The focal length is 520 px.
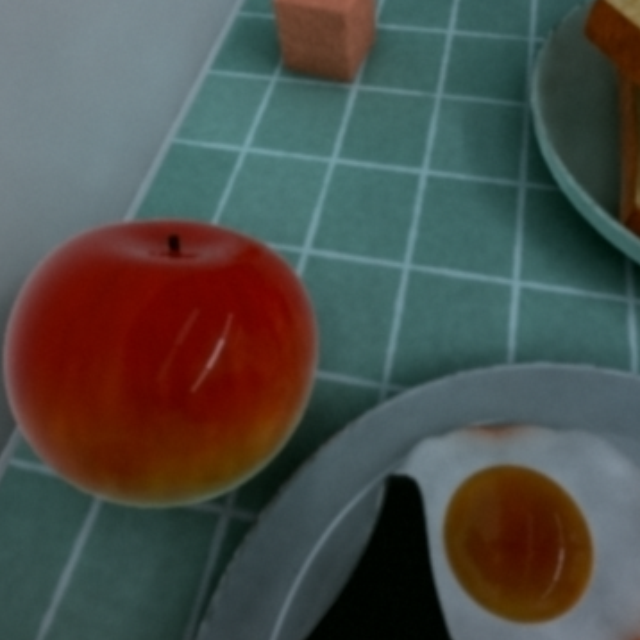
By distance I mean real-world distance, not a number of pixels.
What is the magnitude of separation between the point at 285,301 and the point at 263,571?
7.0 cm

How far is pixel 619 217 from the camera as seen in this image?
183 millimetres

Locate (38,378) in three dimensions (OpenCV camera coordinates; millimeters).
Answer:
(-54, 11, 104)

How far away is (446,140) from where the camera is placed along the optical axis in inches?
8.50

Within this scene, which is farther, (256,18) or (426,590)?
(256,18)

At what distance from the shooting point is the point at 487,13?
0.25 metres

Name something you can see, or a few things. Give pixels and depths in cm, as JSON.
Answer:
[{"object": "red fruit", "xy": [168, 317], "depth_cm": 10.3}, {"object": "orange-red cube", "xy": [333, 16], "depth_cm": 21.1}]

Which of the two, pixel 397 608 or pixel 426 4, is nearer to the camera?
pixel 397 608

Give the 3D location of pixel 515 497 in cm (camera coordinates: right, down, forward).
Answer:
(5.0, 4.5, 12.8)

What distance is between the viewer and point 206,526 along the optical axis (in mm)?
155

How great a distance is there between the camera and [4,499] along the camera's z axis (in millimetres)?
165

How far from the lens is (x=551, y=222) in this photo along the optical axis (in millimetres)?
191

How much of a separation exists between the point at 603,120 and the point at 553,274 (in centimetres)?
8.0

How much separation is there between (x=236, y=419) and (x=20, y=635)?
0.322ft

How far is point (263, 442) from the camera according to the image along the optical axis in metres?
0.12

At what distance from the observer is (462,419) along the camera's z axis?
0.15 metres

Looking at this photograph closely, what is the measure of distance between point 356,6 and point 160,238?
5.97 inches

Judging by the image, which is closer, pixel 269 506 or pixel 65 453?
pixel 65 453
